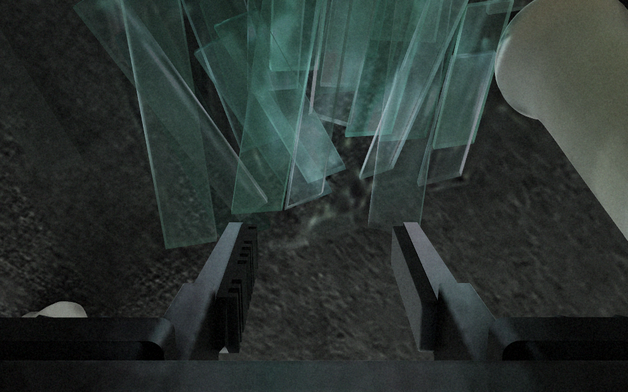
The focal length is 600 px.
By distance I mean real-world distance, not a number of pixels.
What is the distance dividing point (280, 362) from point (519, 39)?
218mm

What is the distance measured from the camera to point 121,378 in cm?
6.1

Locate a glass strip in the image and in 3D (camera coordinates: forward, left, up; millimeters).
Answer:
(421, 45), at (247, -44, 63)

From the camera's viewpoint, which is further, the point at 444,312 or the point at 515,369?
the point at 444,312

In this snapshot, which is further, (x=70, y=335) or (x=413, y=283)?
(x=413, y=283)

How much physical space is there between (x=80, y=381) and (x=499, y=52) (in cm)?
23.5

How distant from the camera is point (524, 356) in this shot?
0.239ft

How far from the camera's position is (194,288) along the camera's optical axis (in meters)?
0.109

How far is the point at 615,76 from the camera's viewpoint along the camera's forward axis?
196 millimetres

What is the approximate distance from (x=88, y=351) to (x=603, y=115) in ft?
0.571

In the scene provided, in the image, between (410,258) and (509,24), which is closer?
(410,258)

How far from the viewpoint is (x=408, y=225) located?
0.153 metres

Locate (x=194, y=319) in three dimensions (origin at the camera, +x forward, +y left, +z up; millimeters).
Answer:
(97, 19, -20)

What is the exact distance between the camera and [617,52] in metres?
0.205

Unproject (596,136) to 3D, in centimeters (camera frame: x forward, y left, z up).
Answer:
(19.0, -9.0, 1.9)

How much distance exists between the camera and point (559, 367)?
63mm

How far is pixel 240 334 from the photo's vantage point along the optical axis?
0.120 meters
